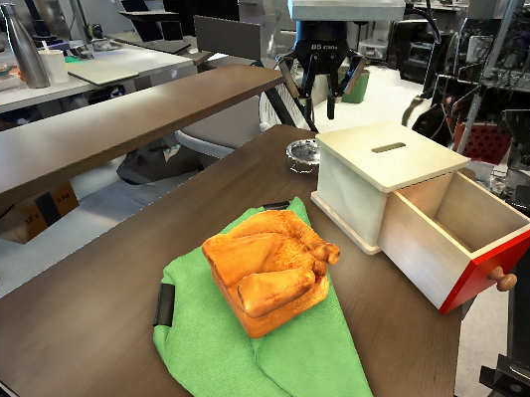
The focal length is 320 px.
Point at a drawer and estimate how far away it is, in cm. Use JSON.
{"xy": [419, 237], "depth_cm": 34.9}
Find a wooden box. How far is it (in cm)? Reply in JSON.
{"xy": [391, 155], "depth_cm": 41.4}
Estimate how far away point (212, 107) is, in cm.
50.7
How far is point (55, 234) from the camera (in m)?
1.409
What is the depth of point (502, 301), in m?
1.256
